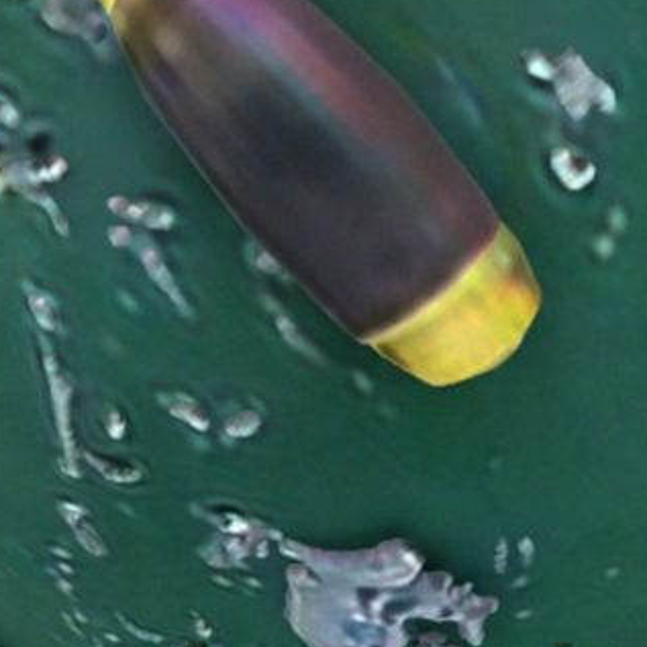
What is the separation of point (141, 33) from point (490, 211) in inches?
1.96

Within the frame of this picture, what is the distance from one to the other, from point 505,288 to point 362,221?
0.020 meters

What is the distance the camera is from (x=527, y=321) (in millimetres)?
75

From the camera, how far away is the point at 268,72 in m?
0.064

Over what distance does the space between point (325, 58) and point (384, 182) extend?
0.017 metres

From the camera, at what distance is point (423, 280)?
69 mm

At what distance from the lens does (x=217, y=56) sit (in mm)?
64

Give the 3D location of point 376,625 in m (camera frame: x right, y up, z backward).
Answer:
(0.011, -0.068, -0.125)

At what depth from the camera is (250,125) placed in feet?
0.216

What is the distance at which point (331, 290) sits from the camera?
74 mm

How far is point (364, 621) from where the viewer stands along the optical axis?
12.5cm

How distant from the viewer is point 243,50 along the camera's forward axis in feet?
0.210

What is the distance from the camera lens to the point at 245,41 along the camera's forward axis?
64mm

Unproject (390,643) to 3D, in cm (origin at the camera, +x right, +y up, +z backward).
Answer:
(1.4, -7.5, -12.7)

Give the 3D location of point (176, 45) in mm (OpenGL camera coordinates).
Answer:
(-18, 33, -65)

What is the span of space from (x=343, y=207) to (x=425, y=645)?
0.117m

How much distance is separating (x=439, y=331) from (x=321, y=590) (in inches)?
3.06
